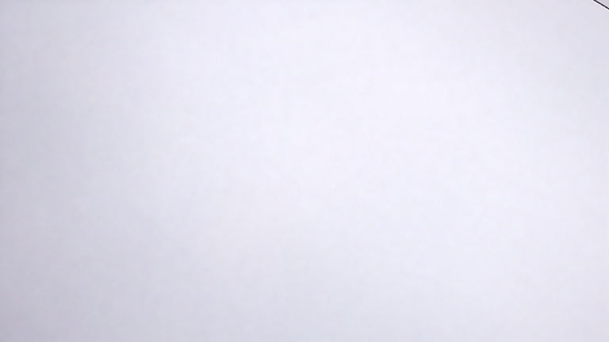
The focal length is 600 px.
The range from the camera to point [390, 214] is 39 cm.
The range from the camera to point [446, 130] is 41 cm.
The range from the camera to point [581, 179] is 40 cm.
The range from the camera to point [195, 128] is 41 cm.
